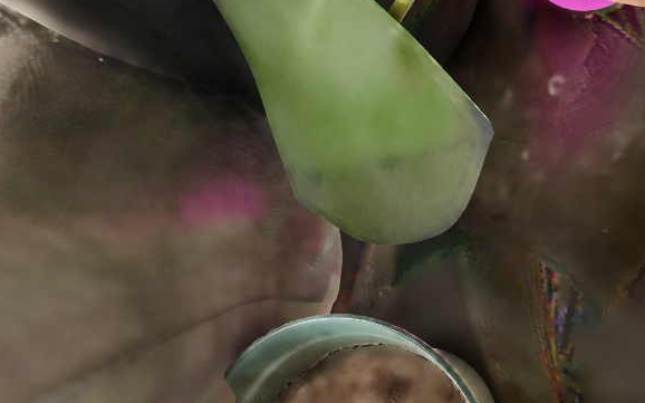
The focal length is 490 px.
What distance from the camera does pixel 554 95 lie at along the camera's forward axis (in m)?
0.219

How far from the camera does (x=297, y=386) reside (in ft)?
0.569

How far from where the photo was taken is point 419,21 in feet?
0.687

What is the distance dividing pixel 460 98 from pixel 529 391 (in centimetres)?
15.8

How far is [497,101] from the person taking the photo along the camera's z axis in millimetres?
231

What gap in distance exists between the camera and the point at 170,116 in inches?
7.11

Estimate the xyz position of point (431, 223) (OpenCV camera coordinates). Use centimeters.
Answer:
(2.0, 0.4, 8.6)

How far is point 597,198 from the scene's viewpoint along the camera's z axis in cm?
19.7

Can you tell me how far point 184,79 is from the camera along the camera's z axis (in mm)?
197

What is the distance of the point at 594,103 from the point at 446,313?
0.117 meters

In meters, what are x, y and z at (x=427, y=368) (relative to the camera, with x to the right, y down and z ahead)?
(0.035, 0.056, 0.155)

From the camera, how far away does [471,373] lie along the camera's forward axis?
0.626 feet

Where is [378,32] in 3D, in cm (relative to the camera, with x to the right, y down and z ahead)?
(1.3, -3.1, 10.3)

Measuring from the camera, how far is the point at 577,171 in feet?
0.671

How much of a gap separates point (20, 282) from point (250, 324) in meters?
0.053
